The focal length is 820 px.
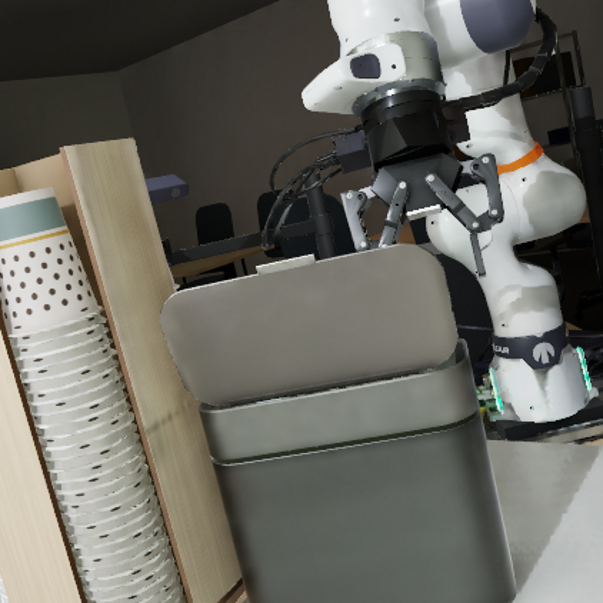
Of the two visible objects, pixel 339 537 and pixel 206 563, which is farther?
pixel 206 563

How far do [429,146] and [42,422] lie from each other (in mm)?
410

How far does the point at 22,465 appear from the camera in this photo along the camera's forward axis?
27.55 inches

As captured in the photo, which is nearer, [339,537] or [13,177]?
[339,537]

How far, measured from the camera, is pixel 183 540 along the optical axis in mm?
740

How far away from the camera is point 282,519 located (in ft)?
2.334

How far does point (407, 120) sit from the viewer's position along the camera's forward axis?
2.368 ft

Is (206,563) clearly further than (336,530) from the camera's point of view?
Yes

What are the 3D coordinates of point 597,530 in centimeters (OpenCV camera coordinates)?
(28.4, 22.0, 79.6)

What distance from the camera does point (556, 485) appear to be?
2.987 feet

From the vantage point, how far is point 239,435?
2.306 feet

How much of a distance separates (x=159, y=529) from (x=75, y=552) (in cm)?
7.6

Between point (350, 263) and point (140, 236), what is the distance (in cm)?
21.6

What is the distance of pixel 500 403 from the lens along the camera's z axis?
1.356 metres

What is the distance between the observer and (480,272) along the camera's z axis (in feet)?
2.358

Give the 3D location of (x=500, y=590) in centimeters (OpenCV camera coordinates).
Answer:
(16.9, 24.5, 70.1)

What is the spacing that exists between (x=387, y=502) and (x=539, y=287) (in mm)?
698
